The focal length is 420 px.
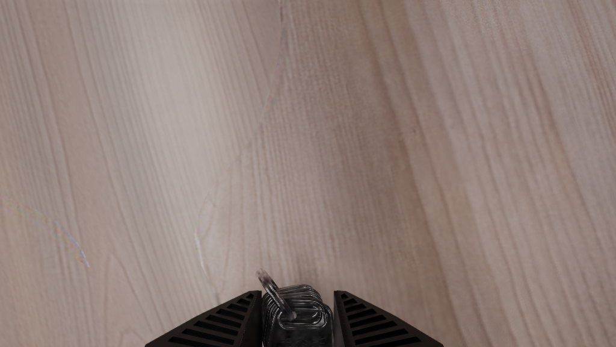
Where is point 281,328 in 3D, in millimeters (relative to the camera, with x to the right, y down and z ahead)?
(-9, 51, 137)

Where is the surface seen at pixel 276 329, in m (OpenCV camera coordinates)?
(-0.010, 0.051, 0.137)

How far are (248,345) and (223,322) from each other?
1.2 centimetres

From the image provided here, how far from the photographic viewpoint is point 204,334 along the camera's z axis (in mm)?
114

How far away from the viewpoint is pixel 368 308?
13.0 cm

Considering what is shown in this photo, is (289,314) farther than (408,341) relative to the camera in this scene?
Yes

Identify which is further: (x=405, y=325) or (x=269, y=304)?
(x=269, y=304)

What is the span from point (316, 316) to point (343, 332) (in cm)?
2.9

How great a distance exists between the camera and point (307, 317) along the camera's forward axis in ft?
0.465

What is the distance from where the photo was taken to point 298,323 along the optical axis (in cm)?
13.9

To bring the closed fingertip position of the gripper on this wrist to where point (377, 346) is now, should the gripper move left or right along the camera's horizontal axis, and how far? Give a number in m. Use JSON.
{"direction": "right", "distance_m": 0.022}

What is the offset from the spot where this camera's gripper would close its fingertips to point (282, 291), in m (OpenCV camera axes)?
(-0.005, -0.013, 0.000)

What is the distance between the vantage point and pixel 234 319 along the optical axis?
4.80 inches

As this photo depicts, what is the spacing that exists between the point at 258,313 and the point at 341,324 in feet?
0.103

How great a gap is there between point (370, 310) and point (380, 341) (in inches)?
0.78

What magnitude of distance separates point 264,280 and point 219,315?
0.018m

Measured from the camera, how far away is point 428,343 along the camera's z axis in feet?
0.356

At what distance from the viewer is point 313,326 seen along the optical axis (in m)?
0.139

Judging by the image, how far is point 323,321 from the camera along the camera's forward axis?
14.0 centimetres

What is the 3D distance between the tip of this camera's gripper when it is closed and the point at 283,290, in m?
0.014

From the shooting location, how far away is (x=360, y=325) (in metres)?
0.121

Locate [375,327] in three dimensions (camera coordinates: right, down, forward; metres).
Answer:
(0.019, 0.044, 0.119)

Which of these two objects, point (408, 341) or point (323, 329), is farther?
point (323, 329)
